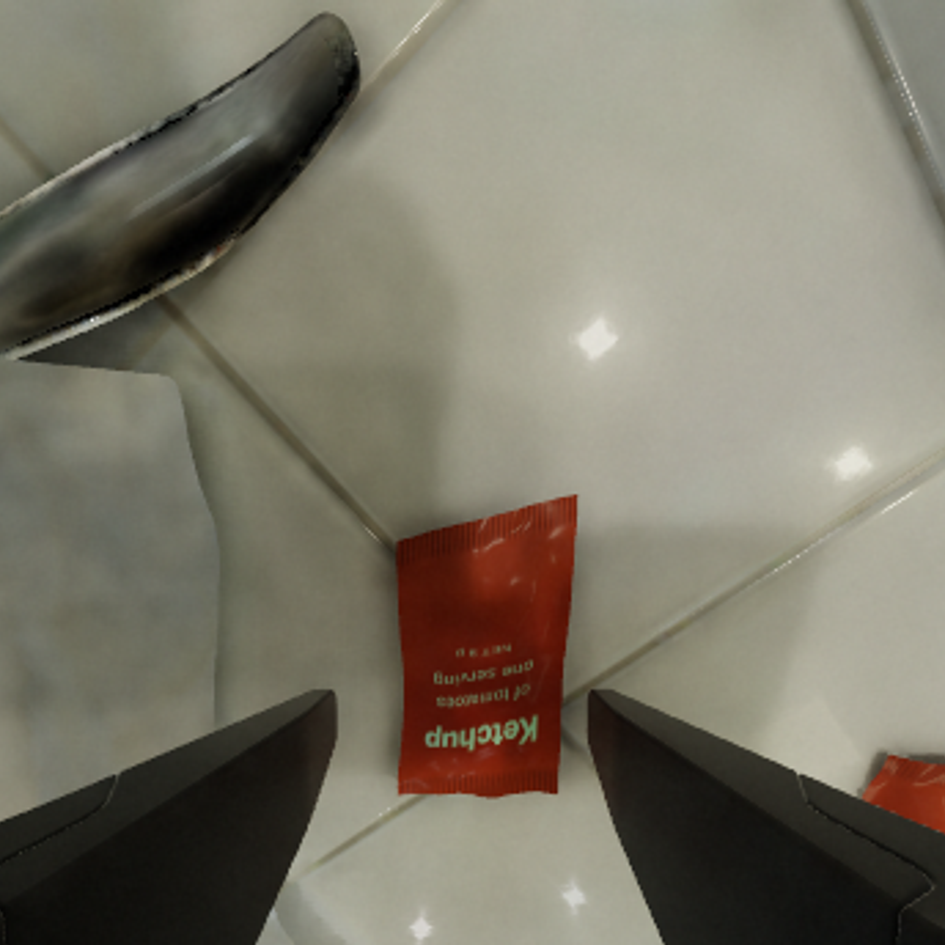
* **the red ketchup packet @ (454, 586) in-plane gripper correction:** Left by 2 mm, then up by 24 mm
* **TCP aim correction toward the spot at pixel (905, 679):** Right by 100 mm, then up by 1 mm
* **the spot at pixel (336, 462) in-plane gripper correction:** Left by 25 mm, then up by 49 mm
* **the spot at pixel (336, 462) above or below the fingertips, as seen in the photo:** Above
